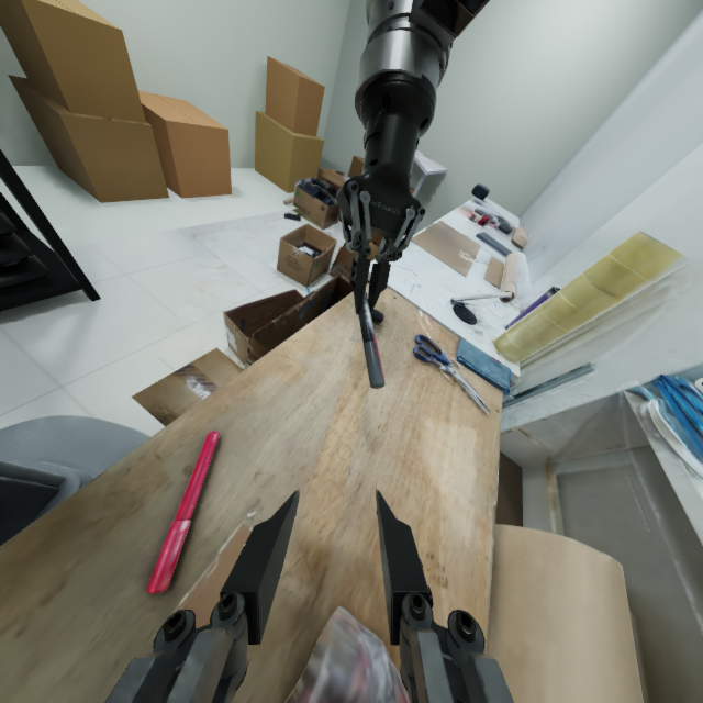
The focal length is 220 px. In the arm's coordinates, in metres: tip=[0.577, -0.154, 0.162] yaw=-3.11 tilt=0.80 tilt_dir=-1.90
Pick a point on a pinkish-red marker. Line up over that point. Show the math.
Pinkish-red marker: at (197, 478)
Where the gripper would land: (293, 505)
Error right in the image ≈ -0.110 m
Error up in the image ≈ 0.021 m
Image right, in the arm's axes = (cos(yaw), sin(yaw)) = (cos(-3.11), sin(-3.11)) = (-1.000, -0.032)
Image up, in the arm's axes = (-sin(yaw), cos(yaw)) = (0.032, -1.000)
Move = error right · image right + error up · image up = -0.110 · (-1.000, -0.032) + 0.021 · (0.032, -1.000) = (0.111, -0.017) m
Goal = tip + move = (0.577, -0.154) + (0.111, -0.017) = (0.688, -0.171) m
Distance to move = √(0.111² + (-0.017)²) = 0.112 m
Lined up before the move (within 0.02 m)? 0.112 ≥ 0.02, so no
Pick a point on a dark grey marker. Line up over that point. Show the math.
Dark grey marker: at (367, 323)
Where the gripper would land: (293, 505)
Error right in the image ≈ 0.029 m
Error up in the image ≈ 0.157 m
Image right, in the arm's axes = (cos(yaw), sin(yaw)) = (cos(-3.11), sin(-3.11)) = (-1.000, -0.032)
Image up, in the arm's axes = (-sin(yaw), cos(yaw)) = (0.032, -1.000)
Move = error right · image right + error up · image up = 0.029 · (-1.000, -0.032) + 0.157 · (0.032, -1.000) = (-0.024, -0.158) m
Goal = tip + move = (0.577, -0.154) + (-0.024, -0.158) = (0.553, -0.312) m
Distance to move = √((-0.024)² + (-0.158)²) = 0.160 m
Lined up before the move (within 0.02 m)? 0.160 ≥ 0.02, so no
